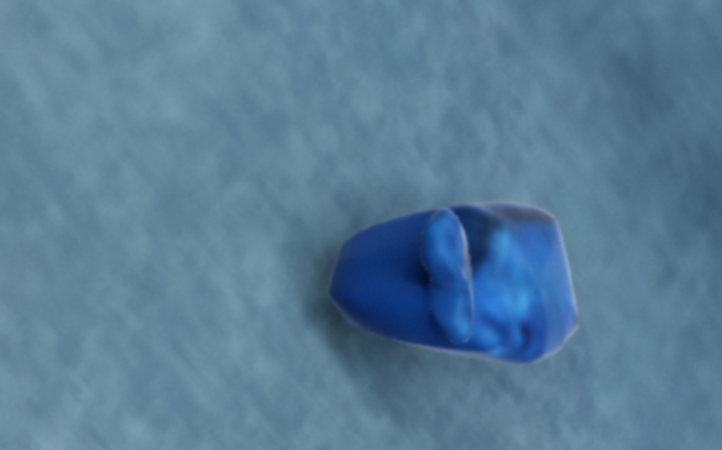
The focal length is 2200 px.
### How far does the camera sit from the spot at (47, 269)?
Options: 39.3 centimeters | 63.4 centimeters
63.4 centimeters

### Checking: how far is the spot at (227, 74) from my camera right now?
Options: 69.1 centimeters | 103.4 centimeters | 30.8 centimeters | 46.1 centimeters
69.1 centimeters

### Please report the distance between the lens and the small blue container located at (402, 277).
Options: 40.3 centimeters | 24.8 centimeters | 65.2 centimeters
65.2 centimeters

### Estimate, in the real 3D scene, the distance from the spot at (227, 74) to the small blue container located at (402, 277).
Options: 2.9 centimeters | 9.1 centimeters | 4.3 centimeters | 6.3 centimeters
9.1 centimeters

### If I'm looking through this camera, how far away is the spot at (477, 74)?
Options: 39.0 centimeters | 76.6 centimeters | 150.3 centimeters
76.6 centimeters

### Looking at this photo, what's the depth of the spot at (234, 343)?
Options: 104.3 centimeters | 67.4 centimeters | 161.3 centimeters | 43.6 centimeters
67.4 centimeters

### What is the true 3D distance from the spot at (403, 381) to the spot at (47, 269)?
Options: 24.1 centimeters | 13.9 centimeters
13.9 centimeters

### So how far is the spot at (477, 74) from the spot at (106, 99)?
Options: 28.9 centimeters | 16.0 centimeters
16.0 centimeters

